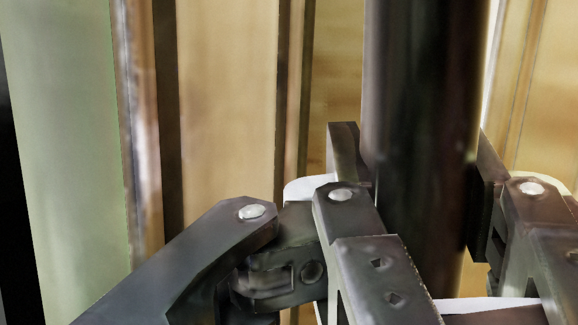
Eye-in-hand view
What depth would a depth sensor at the camera report for point x=189, y=117? 5.7 inches
Find the real distance, not the image one, between point x=189, y=117 and point x=383, y=253. 2.5 inches
Determine whether point x=412, y=146 or point x=383, y=253 is closer to the camera. point x=383, y=253
